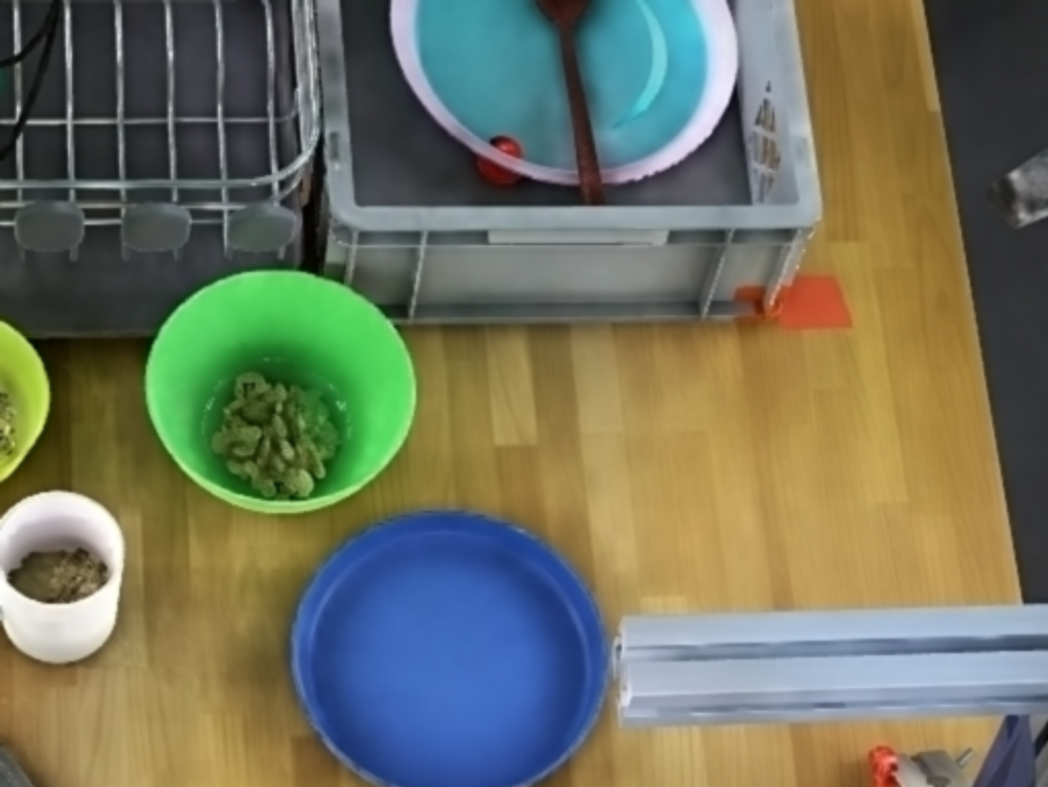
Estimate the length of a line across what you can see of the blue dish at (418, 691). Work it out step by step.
True span ≈ 18.6 cm
Edges: (290, 657), (608, 657)
Span in the image = 608 - 290 = 318 px
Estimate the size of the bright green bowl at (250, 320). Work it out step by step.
True span ≈ 15.1 cm
Edges: (189, 297), (370, 478)
Span in the image = √((370 - 189)² + (478 - 297)²) = 256 px
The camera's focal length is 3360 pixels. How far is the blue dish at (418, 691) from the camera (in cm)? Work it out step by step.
Depth = focal length × true span / span in the image = 3360 × 18.6 / 318 = 196.5 cm
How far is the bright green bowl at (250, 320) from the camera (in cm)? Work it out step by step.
Depth = focal length × true span / span in the image = 3360 × 15.1 / 256 = 198.2 cm
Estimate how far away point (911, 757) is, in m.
1.995
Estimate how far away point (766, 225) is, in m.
2.008
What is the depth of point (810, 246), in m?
2.149
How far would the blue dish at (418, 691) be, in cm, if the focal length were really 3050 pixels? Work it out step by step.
Depth = focal length × true span / span in the image = 3050 × 18.6 / 318 = 178.4 cm
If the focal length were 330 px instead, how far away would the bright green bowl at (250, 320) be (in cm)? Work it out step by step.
Depth = focal length × true span / span in the image = 330 × 15.1 / 256 = 19.5 cm
